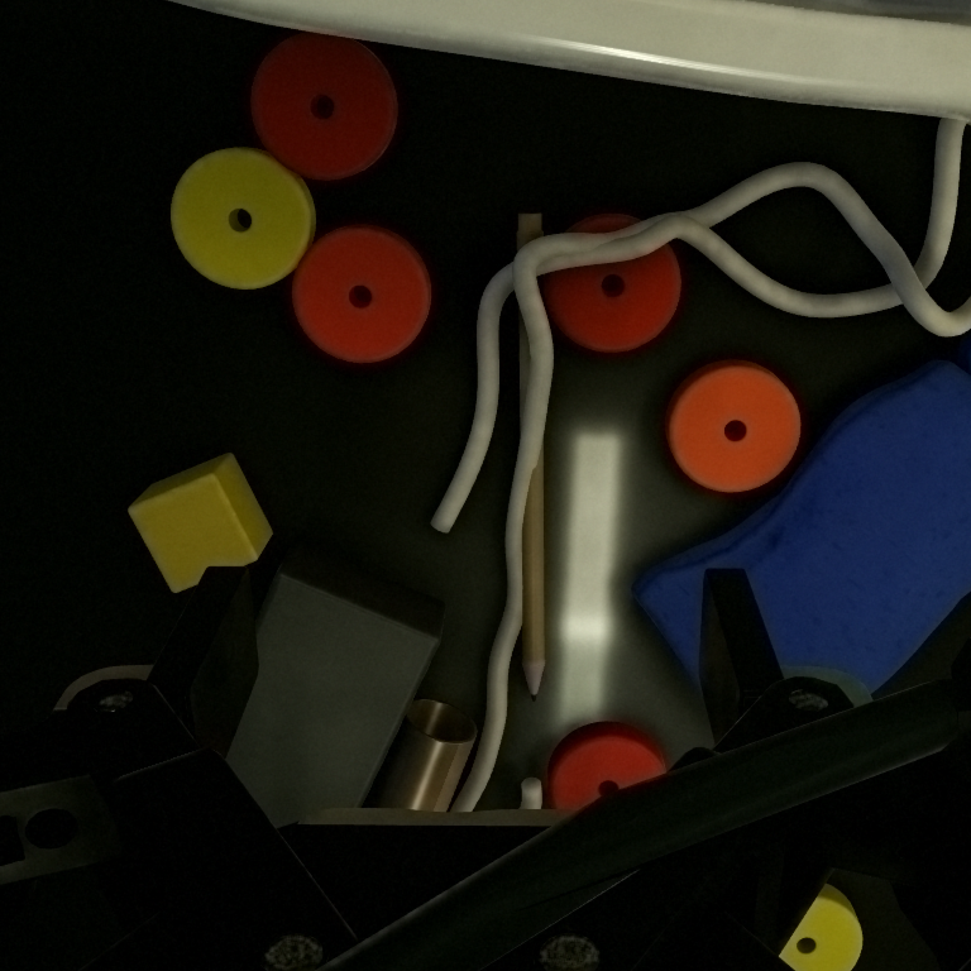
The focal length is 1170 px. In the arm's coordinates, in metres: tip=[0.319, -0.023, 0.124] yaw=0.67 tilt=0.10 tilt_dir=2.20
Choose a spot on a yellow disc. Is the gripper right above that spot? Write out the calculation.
Yellow disc: pixel (213, 247)
Where the gripper would land: (497, 407)
Offset right in the image ~ -0.075 m
Offset up in the image ~ 0.047 m
Image right, in the arm's axes = (cos(yaw), sin(yaw)) = (cos(0.67), sin(0.67)) = (0.784, 0.621)
Image up, in the arm's axes = (-sin(yaw), cos(yaw)) = (-0.621, 0.784)
Move = offset right * image right + offset up * image up = -0.075 * (0.784, 0.621) + 0.047 * (-0.621, 0.784) = (-0.088, -0.010) m
New position = tip + move = (0.319, -0.023) + (-0.088, -0.010) = (0.231, -0.033) m
Length of the move = sqrt((-0.088)**2 + (-0.010)**2) = 0.089 m
Lined up (within 0.02 m)? 0.089 >= 0.02, so no
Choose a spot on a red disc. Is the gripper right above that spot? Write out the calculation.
Red disc: pixel (301, 140)
Where the gripper would land: (497, 407)
Offset right in the image ~ -0.050 m
Offset up in the image ~ 0.074 m
Image right, in the arm's axes = (cos(yaw), sin(yaw)) = (cos(0.67), sin(0.67)) = (0.784, 0.621)
Image up, in the arm's axes = (-sin(yaw), cos(yaw)) = (-0.621, 0.784)
Move = offset right * image right + offset up * image up = -0.050 * (0.784, 0.621) + 0.074 * (-0.621, 0.784) = (-0.085, 0.027) m
New position = tip + move = (0.319, -0.023) + (-0.085, 0.027) = (0.234, 0.004) m
Length of the move = sqrt((-0.085)**2 + 0.027**2) = 0.089 m
Lined up (within 0.02 m)? 0.089 >= 0.02, so no
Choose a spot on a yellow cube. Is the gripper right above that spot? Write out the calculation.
Yellow cube: pixel (195, 501)
Where the gripper would land: (497, 407)
Offset right in the image ~ -0.082 m
Offset up in the image ~ -0.021 m
Image right, in the arm's axes = (cos(yaw), sin(yaw)) = (cos(0.67), sin(0.67)) = (0.784, 0.621)
Image up, in the arm's axes = (-sin(yaw), cos(yaw)) = (-0.621, 0.784)
Move = offset right * image right + offset up * image up = -0.082 * (0.784, 0.621) + (-0.021) * (-0.621, 0.784) = (-0.051, -0.067) m
New position = tip + move = (0.319, -0.023) + (-0.051, -0.067) = (0.268, -0.090) m
Length of the move = sqrt((-0.051)**2 + (-0.067)**2) = 0.084 m
Lined up (within 0.02 m)? 0.084 >= 0.02, so no
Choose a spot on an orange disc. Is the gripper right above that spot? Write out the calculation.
Orange disc: pixel (745, 462)
Where the gripper would land: (497, 407)
Offset right in the image ~ 0.070 m
Offset up in the image ~ -0.013 m
Image right, in the arm's axes = (cos(yaw), sin(yaw)) = (cos(0.67), sin(0.67)) = (0.784, 0.621)
Image up, in the arm's axes = (-sin(yaw), cos(yaw)) = (-0.621, 0.784)
Move = offset right * image right + offset up * image up = 0.070 * (0.784, 0.621) + (-0.013) * (-0.621, 0.784) = (0.063, 0.033) m
New position = tip + move = (0.319, -0.023) + (0.063, 0.033) = (0.382, 0.010) m
Length of the move = sqrt(0.063**2 + 0.033**2) = 0.071 m
Lined up (within 0.02 m)? 0.071 >= 0.02, so no
